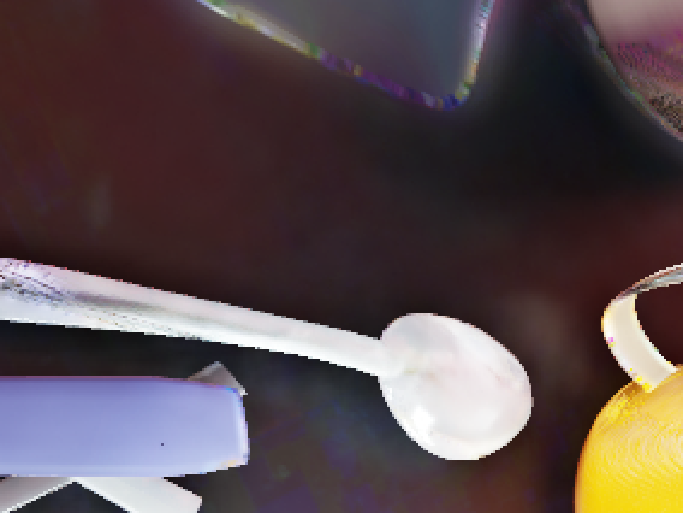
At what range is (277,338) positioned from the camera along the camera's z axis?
10.68 inches

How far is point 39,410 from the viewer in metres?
0.211

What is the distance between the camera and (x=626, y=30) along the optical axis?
13.94 inches

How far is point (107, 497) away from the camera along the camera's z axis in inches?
9.89

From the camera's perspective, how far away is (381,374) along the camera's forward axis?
0.284 meters

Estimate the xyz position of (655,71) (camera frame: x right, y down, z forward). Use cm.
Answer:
(9.2, -5.4, 35.5)

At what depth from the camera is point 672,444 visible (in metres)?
0.301

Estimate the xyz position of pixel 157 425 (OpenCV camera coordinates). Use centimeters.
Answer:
(-3.6, 3.3, 22.6)

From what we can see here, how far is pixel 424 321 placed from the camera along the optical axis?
29.7cm

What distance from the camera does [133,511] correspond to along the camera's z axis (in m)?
0.252
